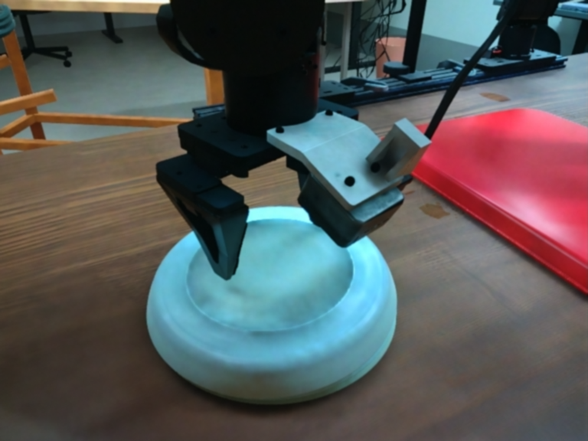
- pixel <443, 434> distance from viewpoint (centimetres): 27.1
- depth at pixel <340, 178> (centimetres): 23.7
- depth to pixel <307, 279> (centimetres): 33.0
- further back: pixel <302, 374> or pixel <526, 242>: pixel <526, 242>
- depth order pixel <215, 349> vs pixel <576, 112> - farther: pixel <576, 112>
